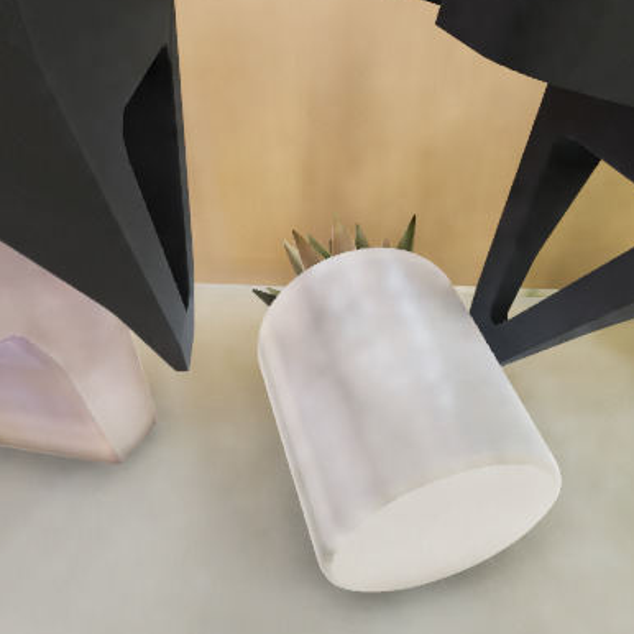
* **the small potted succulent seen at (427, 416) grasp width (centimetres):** 4.7
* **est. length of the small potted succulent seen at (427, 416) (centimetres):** 9.7
